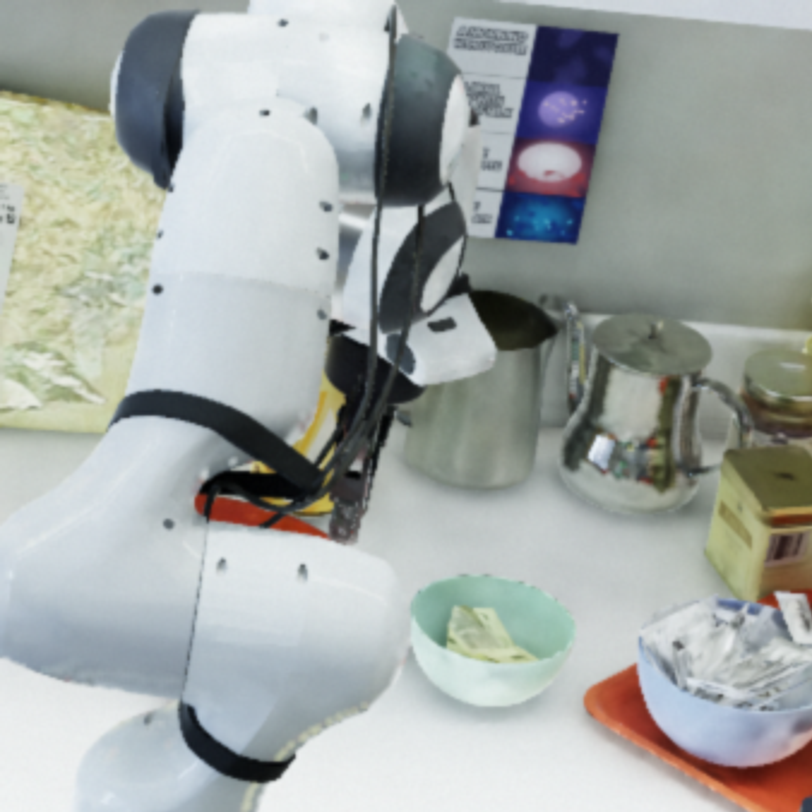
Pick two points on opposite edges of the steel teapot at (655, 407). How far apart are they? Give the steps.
Real span ≈ 15.1 cm
Edge pixels: (652, 513), (658, 315)
Apparent span = √((658 − 652)² + (513 − 315)²) = 198 px
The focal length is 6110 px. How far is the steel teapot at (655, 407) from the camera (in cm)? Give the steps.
Distance = focal length × real span / apparent span = 6110 × 15.1 / 198 = 466.0 cm
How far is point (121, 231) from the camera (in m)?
4.523
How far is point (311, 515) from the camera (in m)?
4.523
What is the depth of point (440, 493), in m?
4.593
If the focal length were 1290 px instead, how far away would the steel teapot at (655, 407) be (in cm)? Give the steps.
Distance = focal length × real span / apparent span = 1290 × 15.1 / 198 = 98.4 cm
